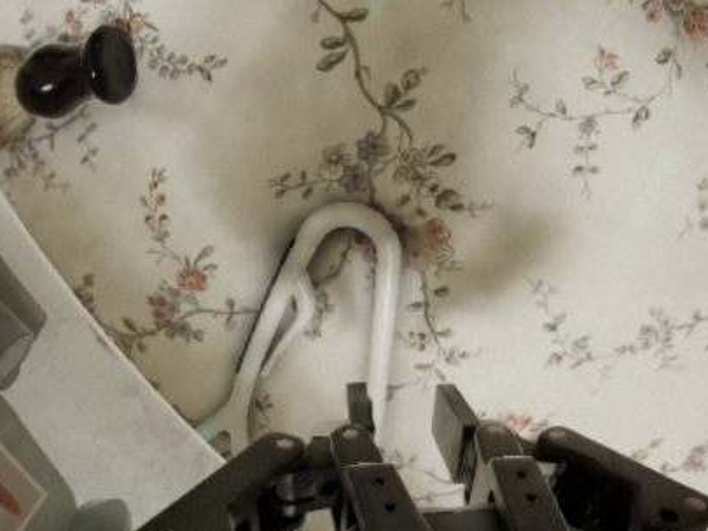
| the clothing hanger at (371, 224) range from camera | 18.4 centimetres |
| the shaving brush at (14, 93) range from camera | 15.0 centimetres |
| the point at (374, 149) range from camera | 17.5 centimetres |
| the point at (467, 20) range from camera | 14.5 centimetres |
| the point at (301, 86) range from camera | 16.2 centimetres |
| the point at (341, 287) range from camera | 20.4 centimetres |
